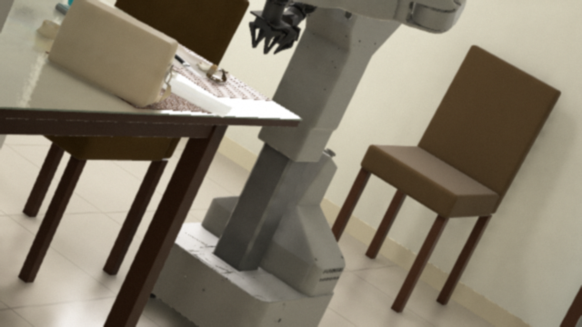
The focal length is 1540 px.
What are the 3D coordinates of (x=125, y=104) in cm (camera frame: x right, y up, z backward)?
(-41.1, 14.7, -380.6)

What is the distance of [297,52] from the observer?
4853 millimetres

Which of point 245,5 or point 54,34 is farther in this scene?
point 245,5

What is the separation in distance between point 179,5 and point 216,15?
0.148 m

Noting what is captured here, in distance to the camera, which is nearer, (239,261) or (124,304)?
(124,304)

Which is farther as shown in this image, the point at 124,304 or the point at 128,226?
the point at 128,226

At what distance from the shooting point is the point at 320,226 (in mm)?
5164

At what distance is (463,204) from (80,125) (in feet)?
8.578

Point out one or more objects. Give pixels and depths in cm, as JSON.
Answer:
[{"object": "brown dining chair", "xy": [70, 176], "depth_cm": 465.2}, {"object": "beige handbag", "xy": [132, 74], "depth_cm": 380.2}, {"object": "white paper towel", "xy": [176, 88], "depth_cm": 416.3}]

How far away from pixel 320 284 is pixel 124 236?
66.8 centimetres

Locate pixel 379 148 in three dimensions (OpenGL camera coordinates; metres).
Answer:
(0.355, 0.060, -6.149)

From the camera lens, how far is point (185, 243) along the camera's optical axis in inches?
196.37

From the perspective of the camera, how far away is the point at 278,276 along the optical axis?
507.2cm

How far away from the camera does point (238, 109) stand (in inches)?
169.01

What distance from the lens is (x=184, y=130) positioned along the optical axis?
13.641 feet

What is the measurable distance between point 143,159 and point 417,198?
4.955 feet

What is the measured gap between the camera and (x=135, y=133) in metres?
3.962

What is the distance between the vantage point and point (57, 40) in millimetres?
3830
